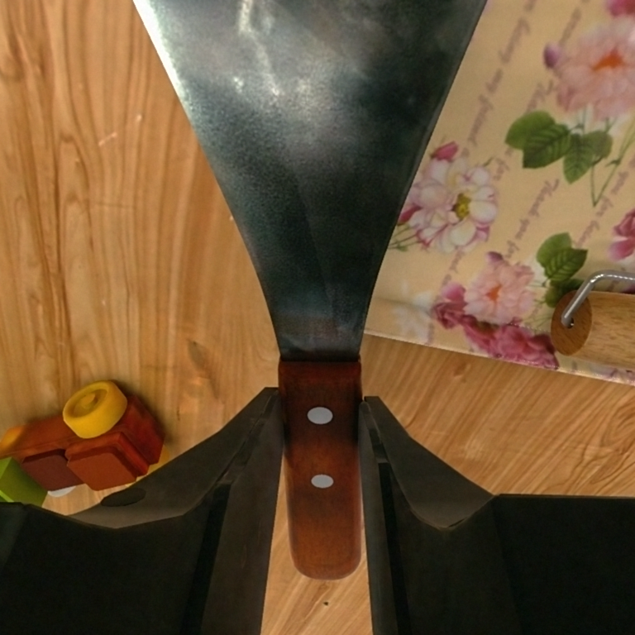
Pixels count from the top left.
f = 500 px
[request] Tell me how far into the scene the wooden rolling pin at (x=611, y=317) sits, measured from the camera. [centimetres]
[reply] 19.2 cm
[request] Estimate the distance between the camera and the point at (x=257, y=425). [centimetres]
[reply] 11.1 cm
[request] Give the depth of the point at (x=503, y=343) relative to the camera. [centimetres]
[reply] 22.4 cm
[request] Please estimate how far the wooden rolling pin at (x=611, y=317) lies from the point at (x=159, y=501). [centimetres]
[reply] 18.2 cm
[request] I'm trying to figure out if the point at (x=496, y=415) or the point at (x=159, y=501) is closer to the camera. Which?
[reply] the point at (x=159, y=501)
